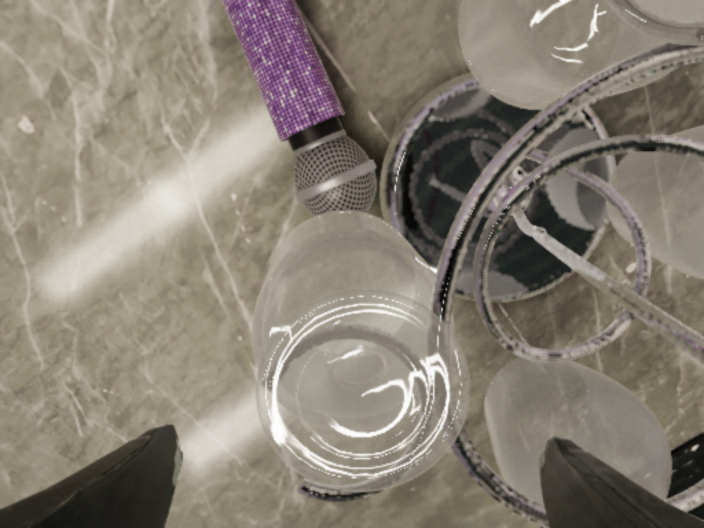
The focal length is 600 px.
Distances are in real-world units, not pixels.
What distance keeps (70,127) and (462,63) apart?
0.246 metres

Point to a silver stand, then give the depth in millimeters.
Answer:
(480, 191), 144 millimeters

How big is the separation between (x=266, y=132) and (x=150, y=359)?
17.3 cm

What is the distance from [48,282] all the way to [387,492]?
275 millimetres

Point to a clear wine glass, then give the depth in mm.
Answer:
(373, 391), 154 mm

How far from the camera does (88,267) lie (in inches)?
15.49

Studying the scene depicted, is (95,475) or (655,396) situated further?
(655,396)

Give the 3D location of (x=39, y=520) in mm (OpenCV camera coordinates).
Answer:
(-46, 38, 88)

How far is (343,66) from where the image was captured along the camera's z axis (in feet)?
1.199

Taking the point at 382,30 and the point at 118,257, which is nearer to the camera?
the point at 382,30

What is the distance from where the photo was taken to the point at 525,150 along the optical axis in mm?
142

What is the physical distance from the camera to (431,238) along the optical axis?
0.366 meters

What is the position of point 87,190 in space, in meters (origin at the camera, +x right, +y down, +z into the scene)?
(-0.169, -0.047, 0.382)

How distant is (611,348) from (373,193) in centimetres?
20.0

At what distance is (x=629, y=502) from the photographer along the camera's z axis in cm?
9.7

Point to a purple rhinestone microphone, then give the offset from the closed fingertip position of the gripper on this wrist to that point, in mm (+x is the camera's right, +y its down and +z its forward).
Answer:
[304,124], offset (-27, -112, 197)

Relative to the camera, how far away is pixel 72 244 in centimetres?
39.0

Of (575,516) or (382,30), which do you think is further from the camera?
(382,30)

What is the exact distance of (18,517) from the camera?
9.0 cm

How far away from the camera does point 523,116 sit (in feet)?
1.148
